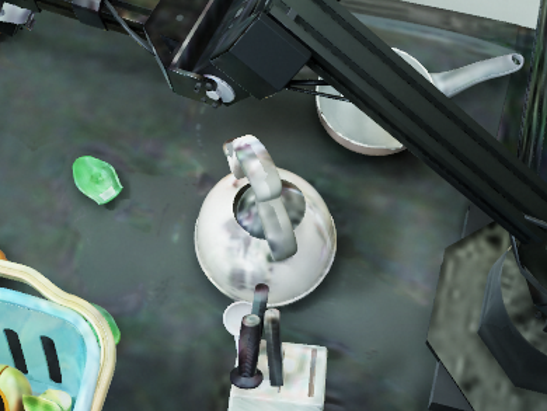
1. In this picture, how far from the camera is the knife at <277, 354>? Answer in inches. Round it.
29 in
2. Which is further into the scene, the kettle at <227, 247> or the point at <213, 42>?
The kettle at <227, 247>
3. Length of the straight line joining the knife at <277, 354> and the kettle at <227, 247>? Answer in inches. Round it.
6 in
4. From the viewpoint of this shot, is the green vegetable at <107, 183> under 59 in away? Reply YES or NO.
YES
